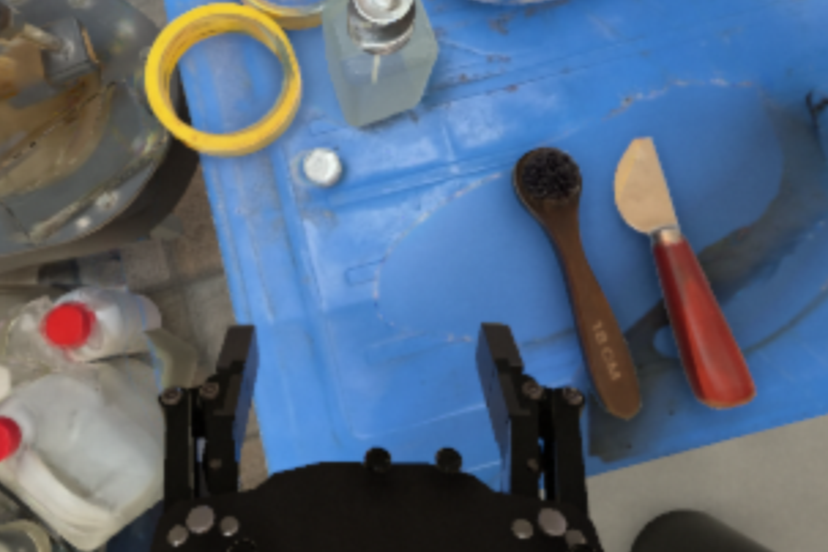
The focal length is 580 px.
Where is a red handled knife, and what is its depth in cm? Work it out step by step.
Pixel: (711, 345)
Endpoints: (626, 150), (730, 406)
Apparent size = sqrt((730 - 626)^2 + (406 - 150)^2) = 276 px
Physical size: about 16.7 cm
Distance from the camera = focal length * physical size / apparent size = 580 * 16.7 / 276 = 35.1 cm
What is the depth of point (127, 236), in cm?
58.9
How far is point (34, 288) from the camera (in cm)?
79.0
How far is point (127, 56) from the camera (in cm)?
52.7
